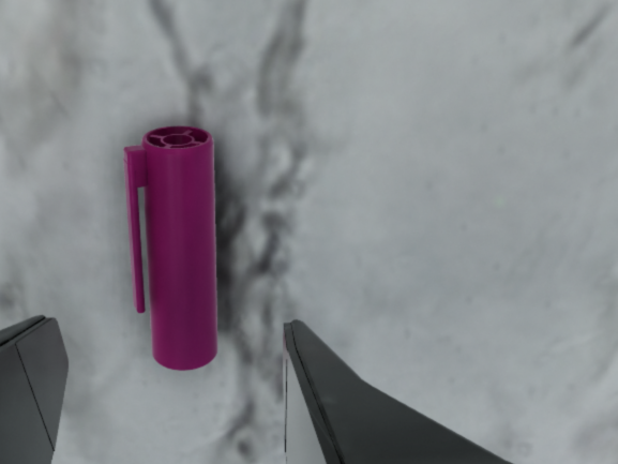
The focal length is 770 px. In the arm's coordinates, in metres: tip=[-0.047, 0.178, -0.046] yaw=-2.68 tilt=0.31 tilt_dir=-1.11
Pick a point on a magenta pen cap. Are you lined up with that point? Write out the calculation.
Magenta pen cap: at (174, 205)
Spot straight below the gripper: (201, 235)
Offset right in the image ≈ -0.004 m
Offset up in the image ≈ 0.007 m
Image right, in the arm's axes = (cos(yaw), sin(yaw)) = (cos(-2.68), sin(-2.68)) = (-0.895, -0.445)
Image up, in the arm's axes = (-sin(yaw), cos(yaw)) = (0.445, -0.895)
Move = offset right * image right + offset up * image up = -0.004 * (-0.895, -0.445) + 0.007 * (0.445, -0.895) = (0.007, -0.004) m
New position = tip + move = (-0.047, 0.178) + (0.007, -0.004) = (-0.040, 0.174) m
Distance to move = sqrt(0.007^2 + (-0.004)^2) = 0.008 m
Lined up (within 0.02 m)? 0.008 < 0.02, so yes
